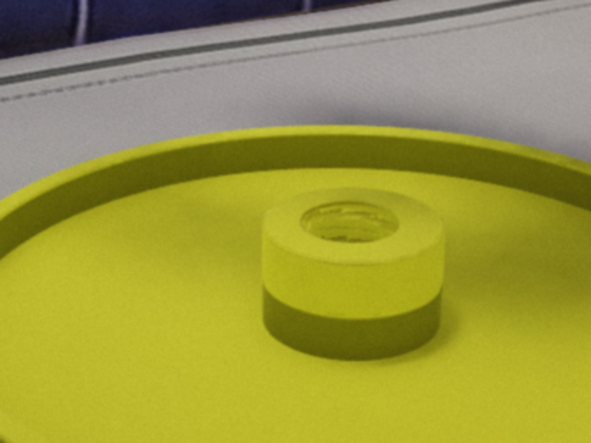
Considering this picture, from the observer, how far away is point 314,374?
1.030 feet

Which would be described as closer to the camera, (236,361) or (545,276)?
(236,361)

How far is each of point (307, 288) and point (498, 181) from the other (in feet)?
0.369

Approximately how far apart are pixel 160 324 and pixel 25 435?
68mm

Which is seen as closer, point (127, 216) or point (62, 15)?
point (127, 216)

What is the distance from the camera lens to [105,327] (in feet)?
1.091

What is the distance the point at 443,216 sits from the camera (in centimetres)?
39.1

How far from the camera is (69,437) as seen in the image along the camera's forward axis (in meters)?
0.291

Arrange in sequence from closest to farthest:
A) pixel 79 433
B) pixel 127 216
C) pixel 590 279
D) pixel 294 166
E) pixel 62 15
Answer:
pixel 79 433
pixel 590 279
pixel 127 216
pixel 294 166
pixel 62 15

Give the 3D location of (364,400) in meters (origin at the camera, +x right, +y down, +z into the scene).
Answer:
(0.014, 0.037, 0.304)

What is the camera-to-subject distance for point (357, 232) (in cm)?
34.2

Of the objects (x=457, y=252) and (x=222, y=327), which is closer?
(x=222, y=327)

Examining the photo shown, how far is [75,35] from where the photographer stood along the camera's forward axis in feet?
1.843

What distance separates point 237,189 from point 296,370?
0.101 m

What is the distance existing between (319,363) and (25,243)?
0.095 metres

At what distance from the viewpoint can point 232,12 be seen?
605 millimetres

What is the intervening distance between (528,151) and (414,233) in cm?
9.2

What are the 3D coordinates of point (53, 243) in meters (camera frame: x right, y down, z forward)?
(-0.062, 0.006, 0.373)

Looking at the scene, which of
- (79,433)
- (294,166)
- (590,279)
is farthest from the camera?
(294,166)

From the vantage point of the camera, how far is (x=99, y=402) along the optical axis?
303 millimetres

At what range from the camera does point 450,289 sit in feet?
1.152

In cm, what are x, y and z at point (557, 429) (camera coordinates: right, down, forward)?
(5.3, 4.2, 29.5)

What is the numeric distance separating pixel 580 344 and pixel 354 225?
0.191ft
